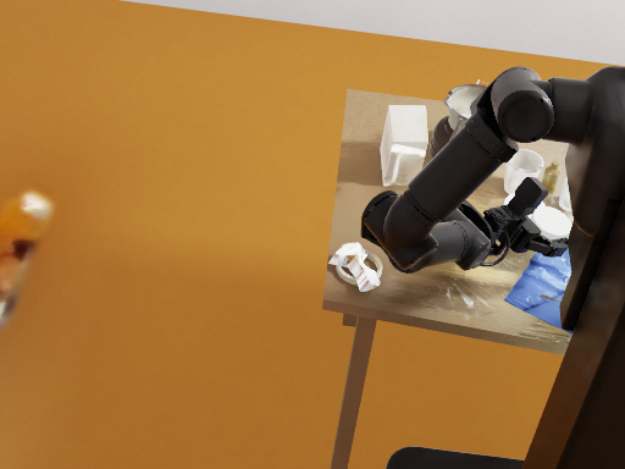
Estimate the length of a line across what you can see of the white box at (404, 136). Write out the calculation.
Physical span ≈ 18.1 cm
Edges: (404, 105), (404, 185)
Apparent span = 185 − 105 = 80 px
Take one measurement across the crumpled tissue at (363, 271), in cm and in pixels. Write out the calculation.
Physical span ≈ 11.6 cm
Edges: (338, 249), (379, 285)
Apparent span = √((379 − 338)² + (285 − 249)²) = 55 px
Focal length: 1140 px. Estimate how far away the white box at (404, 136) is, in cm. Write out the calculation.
Distance from the camera = focal length × physical span / apparent span = 1140 × 18.1 / 80 = 257.9 cm
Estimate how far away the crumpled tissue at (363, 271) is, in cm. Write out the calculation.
Distance from the camera = focal length × physical span / apparent span = 1140 × 11.6 / 55 = 240.4 cm
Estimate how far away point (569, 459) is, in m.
1.863
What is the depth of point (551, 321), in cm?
232.3
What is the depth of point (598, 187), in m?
1.705
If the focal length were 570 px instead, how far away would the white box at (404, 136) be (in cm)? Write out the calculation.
Distance from the camera = focal length × physical span / apparent span = 570 × 18.1 / 80 = 129.0 cm
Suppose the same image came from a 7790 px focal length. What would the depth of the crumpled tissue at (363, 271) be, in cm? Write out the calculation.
Distance from the camera = focal length × physical span / apparent span = 7790 × 11.6 / 55 = 1643.0 cm
